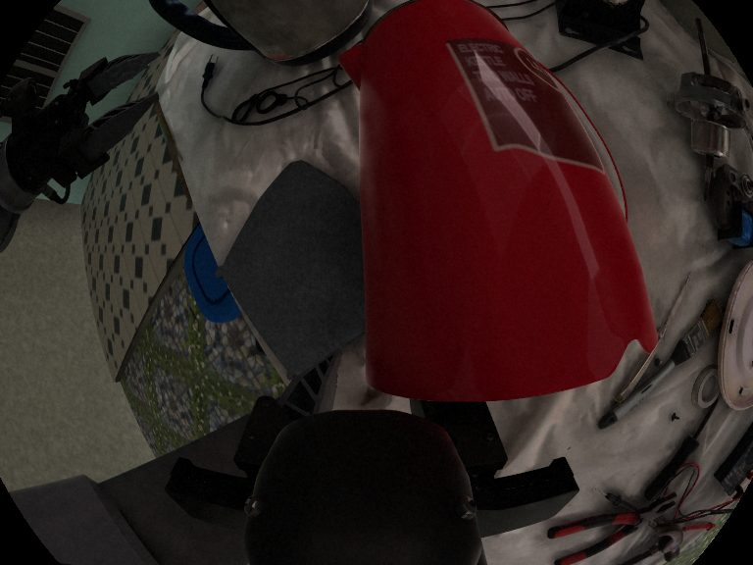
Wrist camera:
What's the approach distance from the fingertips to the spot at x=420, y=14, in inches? Roughly 1.5 inches.
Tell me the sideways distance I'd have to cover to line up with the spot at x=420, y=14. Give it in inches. 1.1 inches right.
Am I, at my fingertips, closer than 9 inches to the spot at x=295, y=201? Yes.
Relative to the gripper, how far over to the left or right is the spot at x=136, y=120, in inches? 7.3 inches left.
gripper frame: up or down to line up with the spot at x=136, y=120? Up.
